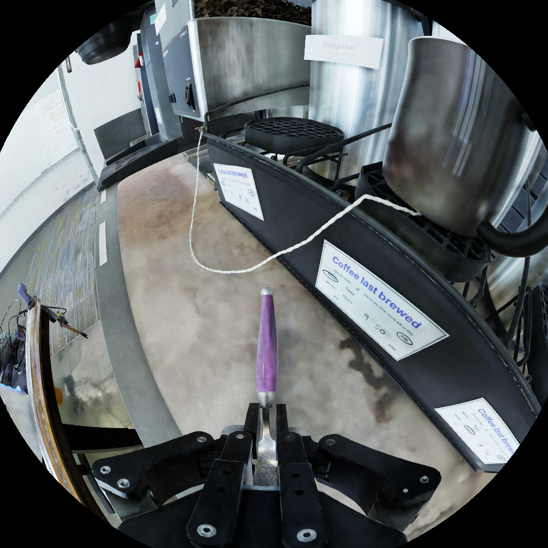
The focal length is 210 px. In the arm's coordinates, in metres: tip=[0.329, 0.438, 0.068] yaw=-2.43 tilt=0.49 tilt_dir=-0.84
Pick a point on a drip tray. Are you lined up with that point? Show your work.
Drip tray: pixel (289, 144)
Where the gripper would land: (268, 414)
Offset right in the picture ~ 0.019 m
Offset up in the picture ~ 0.200 m
Picture right, in the arm's axes = (cos(yaw), sin(yaw)) = (cos(-2.43), sin(-2.43)) = (-0.757, -0.653)
Picture up, in the arm's axes = (-sin(yaw), cos(yaw)) = (0.653, -0.757)
Move = offset right * picture right + offset up * picture up = 0.019 * (-0.757, -0.653) + 0.200 * (0.653, -0.757) = (0.116, -0.164) m
Goal = tip + move = (0.329, 0.438) + (0.116, -0.164) = (0.445, 0.274) m
Distance to move = sqrt(0.116**2 + (-0.164)**2) = 0.201 m
Lined up (within 0.02 m)? 0.201 >= 0.02, so no
